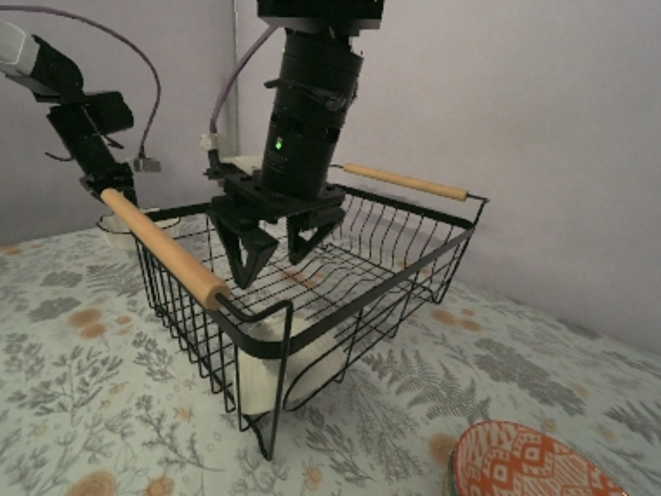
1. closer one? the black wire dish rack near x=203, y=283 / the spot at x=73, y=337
black wire dish rack near x=203, y=283
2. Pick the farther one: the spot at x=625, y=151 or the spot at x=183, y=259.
spot at x=625, y=151
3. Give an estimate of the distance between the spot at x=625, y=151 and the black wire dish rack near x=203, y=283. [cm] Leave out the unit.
58.6
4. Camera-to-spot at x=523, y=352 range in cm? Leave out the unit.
45.7
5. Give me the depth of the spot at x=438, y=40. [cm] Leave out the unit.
54.0
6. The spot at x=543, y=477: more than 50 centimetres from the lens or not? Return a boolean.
false
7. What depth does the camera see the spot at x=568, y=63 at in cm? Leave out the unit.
46.1
